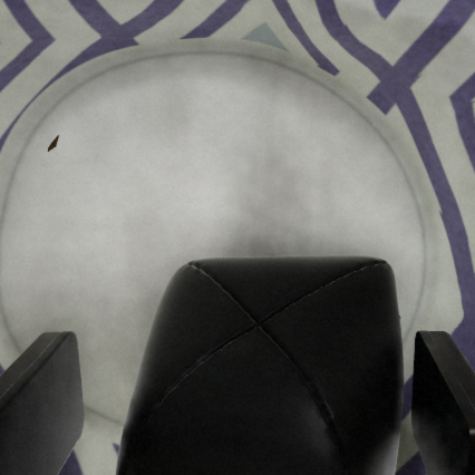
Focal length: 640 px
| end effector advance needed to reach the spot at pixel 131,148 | 1.9 centimetres. |
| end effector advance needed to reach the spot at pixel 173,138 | 1.9 centimetres. |
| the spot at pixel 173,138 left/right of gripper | Left. |
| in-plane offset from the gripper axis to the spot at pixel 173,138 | Left 1.7 centimetres, up 4.5 centimetres. |
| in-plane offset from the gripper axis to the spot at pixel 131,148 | Left 2.7 centimetres, up 4.3 centimetres. |
